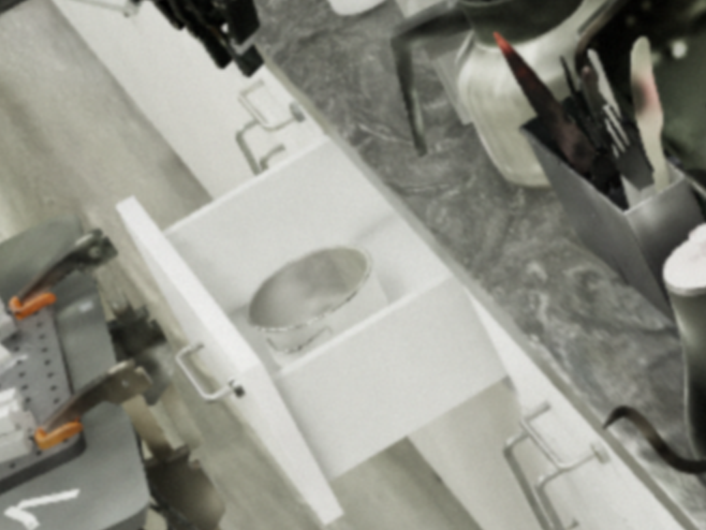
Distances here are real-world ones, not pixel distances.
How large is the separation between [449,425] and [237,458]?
854mm

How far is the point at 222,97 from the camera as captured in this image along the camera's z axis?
517.7 cm

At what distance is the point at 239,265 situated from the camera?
4.445m

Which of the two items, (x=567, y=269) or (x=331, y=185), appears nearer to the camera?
(x=567, y=269)

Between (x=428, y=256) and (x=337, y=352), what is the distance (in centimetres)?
28.8

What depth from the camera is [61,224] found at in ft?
15.186

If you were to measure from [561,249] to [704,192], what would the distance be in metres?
0.357

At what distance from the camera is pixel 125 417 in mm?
4259

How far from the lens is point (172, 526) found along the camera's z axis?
14.205ft

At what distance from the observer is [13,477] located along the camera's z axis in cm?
423.4

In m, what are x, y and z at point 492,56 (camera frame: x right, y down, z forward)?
(0.111, -0.166, 3.972)

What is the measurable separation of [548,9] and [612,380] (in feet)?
1.203

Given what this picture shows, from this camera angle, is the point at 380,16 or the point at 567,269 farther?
the point at 380,16

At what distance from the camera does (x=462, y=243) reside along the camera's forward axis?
3999 millimetres

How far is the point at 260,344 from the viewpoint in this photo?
4.388 meters

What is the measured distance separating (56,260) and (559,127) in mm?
893

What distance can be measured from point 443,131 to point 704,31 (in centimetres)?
42.9

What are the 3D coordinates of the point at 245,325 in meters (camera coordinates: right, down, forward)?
(-0.095, 0.053, 4.429)

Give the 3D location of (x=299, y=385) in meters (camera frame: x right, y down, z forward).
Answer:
(-0.044, 0.099, 4.122)

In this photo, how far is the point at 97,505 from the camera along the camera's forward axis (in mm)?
4151
